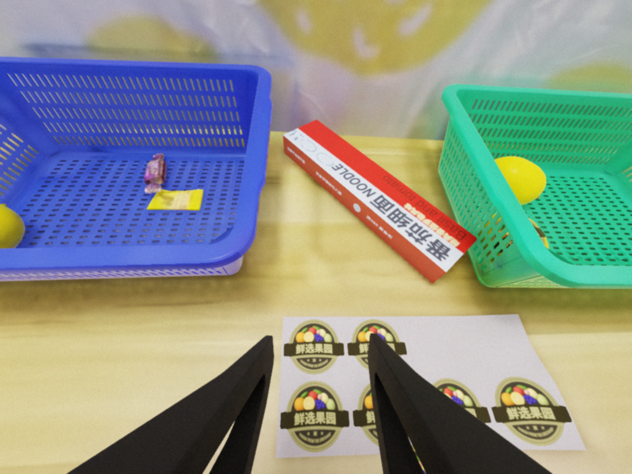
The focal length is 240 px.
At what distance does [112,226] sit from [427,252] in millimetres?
357

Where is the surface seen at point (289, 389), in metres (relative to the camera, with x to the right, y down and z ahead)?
(-0.023, 0.133, 0.212)

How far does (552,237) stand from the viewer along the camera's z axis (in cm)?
31.7

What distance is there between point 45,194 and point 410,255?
1.472 ft

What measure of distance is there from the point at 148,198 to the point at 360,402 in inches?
13.02

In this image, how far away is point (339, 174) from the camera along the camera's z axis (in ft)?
1.025

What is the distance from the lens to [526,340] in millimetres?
239

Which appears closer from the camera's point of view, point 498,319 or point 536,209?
point 498,319

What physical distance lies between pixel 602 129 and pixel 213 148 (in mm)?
545

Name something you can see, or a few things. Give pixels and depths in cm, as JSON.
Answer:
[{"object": "blue plastic basket", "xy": [63, 231], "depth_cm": 27.8}, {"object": "green plastic basket", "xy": [580, 220], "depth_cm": 33.0}, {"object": "purple wrapped candy", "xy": [153, 175], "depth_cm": 30.6}, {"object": "yellow wrapped candy", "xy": [195, 197], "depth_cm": 30.5}, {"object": "red noodle box", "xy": [434, 252], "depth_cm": 25.9}]

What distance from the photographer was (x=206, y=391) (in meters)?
0.064

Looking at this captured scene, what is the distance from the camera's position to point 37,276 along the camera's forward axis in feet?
0.753

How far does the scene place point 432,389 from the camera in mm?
62

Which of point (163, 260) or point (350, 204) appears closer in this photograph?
point (163, 260)

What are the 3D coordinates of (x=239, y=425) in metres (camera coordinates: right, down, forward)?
(-0.026, 0.065, 0.084)

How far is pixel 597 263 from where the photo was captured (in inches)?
11.59

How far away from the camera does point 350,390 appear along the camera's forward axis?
0.703ft

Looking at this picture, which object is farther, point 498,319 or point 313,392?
point 498,319
